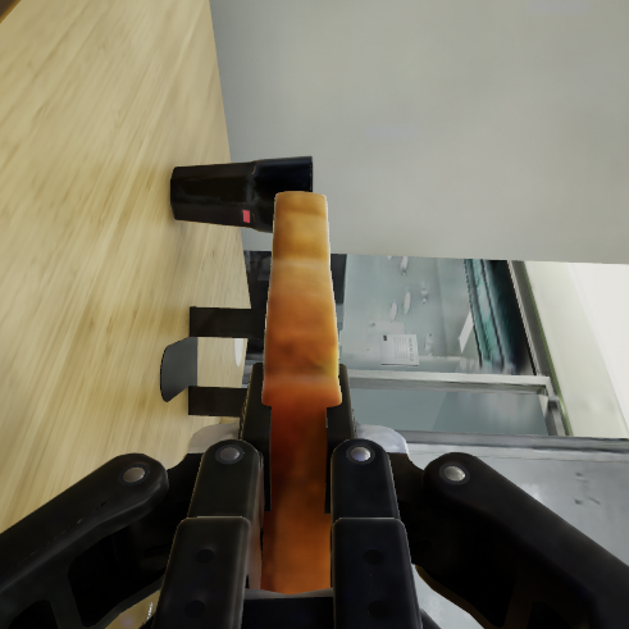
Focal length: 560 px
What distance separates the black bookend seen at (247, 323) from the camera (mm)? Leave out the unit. 599
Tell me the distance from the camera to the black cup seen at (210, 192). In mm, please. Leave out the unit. 514
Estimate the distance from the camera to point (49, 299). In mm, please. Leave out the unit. 299
